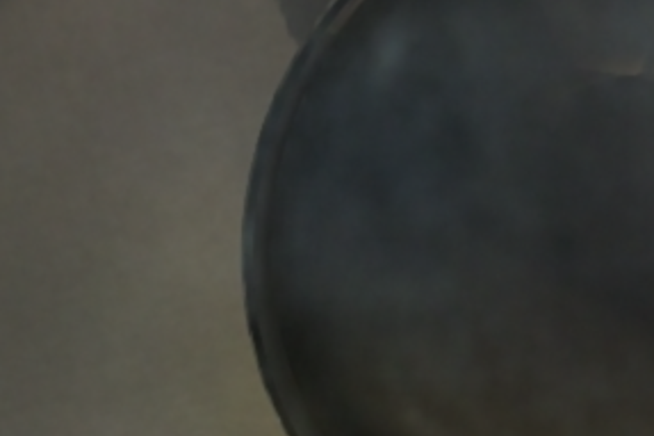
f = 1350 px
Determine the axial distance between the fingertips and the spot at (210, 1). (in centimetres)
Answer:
10.2 centimetres
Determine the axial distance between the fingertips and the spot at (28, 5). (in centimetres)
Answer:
10.2 centimetres
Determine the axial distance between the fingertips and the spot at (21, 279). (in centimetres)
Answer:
7.7 centimetres
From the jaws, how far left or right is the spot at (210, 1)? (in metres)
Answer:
left by 0.051 metres
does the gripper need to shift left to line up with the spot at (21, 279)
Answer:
yes
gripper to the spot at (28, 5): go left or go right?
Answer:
left
